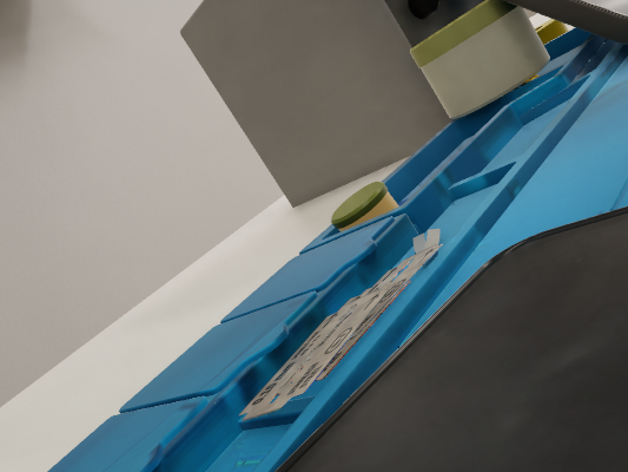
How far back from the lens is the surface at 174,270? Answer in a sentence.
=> It's about 1499 millimetres away.
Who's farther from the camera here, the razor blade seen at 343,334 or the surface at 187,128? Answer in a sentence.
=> The surface at 187,128 is the farther one.
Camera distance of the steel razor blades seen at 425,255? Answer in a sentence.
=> I'd say 159 millimetres.
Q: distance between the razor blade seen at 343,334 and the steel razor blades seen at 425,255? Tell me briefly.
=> roughly 33 millimetres
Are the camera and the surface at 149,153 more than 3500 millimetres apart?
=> No
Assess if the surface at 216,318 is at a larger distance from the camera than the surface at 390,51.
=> No
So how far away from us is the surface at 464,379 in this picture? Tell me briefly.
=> Roughly 75 millimetres from the viewpoint.
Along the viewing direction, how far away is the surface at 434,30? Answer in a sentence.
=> Its depth is about 355 millimetres.
